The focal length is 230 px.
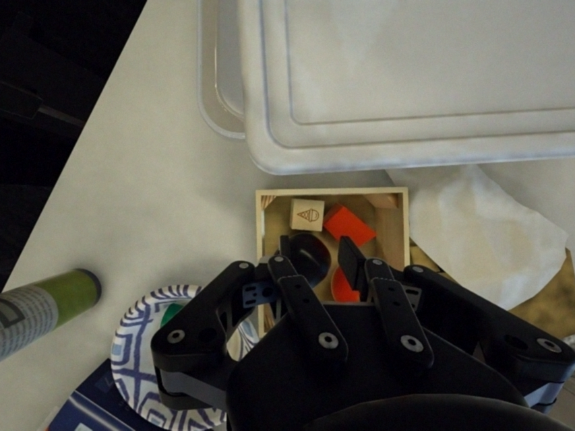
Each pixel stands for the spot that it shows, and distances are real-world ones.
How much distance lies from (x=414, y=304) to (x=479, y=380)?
5.2 centimetres

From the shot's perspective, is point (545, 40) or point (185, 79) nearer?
point (545, 40)

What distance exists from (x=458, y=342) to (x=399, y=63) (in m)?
0.143

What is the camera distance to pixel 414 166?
0.137m

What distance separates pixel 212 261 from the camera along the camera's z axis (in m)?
0.248

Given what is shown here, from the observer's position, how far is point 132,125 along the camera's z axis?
233 millimetres

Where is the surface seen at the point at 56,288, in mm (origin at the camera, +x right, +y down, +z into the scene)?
(-213, 67, 195)

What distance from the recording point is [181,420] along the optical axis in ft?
0.732

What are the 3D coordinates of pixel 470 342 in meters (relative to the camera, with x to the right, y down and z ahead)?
(0.078, 0.055, 0.103)

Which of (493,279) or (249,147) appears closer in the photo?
(249,147)

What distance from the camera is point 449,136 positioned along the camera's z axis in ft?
0.439

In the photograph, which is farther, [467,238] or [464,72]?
[467,238]

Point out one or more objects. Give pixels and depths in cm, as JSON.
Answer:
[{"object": "wooden picture cube", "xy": [300, 209], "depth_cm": 21.5}, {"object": "red block", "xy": [342, 223], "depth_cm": 22.1}]

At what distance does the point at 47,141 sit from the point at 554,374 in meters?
0.538

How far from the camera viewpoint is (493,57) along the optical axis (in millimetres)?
134

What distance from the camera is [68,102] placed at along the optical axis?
739 millimetres

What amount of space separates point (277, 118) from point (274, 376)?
0.118 meters

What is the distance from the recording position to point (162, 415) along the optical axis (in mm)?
222
